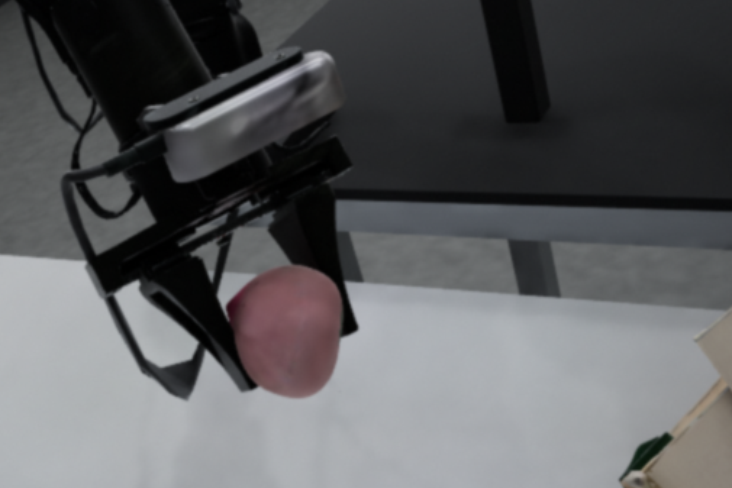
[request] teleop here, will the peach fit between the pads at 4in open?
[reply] Yes.
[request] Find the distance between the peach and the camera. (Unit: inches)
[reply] 20.5in.
